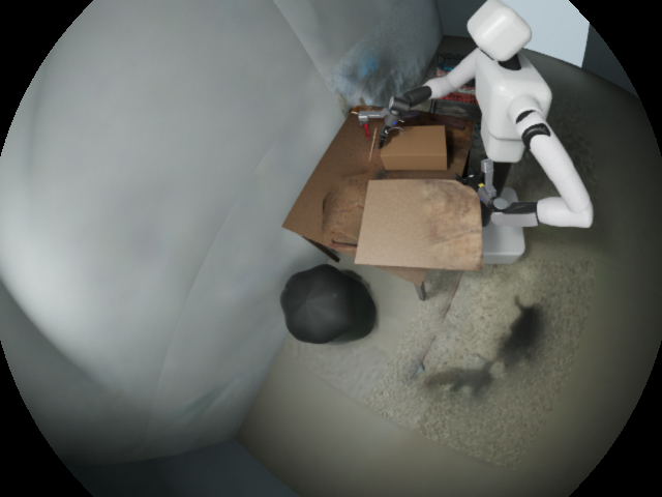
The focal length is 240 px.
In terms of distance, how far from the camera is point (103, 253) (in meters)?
0.577

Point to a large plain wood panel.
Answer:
[429, 221]

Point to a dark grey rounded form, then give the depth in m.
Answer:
(338, 302), 1.156 m

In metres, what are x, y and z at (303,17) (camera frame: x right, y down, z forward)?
(-0.144, -1.217, 0.815)

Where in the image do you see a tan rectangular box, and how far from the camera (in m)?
[431, 142], 0.937 m

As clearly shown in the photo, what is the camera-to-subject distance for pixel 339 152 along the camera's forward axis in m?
1.293

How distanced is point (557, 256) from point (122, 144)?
8.040 feet

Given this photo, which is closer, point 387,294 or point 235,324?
point 235,324

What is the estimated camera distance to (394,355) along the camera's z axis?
1429 millimetres

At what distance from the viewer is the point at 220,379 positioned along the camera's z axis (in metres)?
1.293

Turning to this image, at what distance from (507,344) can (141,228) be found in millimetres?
2032

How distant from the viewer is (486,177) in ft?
2.288

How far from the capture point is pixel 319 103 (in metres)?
1.190

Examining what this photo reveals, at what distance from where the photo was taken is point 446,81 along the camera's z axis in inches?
30.04

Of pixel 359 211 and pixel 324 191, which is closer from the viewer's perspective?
pixel 359 211

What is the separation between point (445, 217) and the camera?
0.904 meters

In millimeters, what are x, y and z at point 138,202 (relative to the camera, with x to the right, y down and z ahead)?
(-700, -167, 647)

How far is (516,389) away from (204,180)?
82.67 inches

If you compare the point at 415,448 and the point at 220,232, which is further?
the point at 415,448

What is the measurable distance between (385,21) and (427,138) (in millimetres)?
1432
